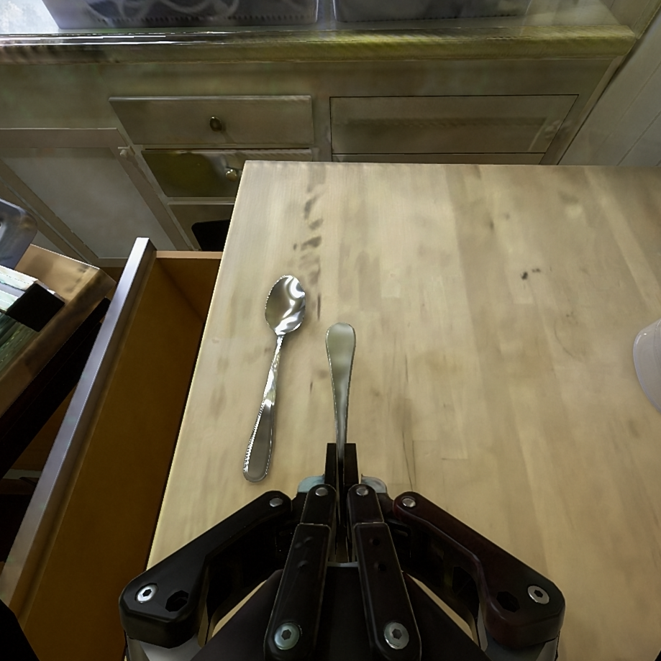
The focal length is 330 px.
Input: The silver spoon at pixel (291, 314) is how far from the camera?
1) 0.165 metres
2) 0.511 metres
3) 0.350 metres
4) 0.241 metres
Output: 3
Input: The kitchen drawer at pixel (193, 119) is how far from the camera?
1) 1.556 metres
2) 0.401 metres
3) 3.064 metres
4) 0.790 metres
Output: 4
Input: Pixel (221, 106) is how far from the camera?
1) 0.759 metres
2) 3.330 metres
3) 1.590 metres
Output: 1
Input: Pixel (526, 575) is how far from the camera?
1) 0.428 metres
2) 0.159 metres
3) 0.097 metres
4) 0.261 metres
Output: 3
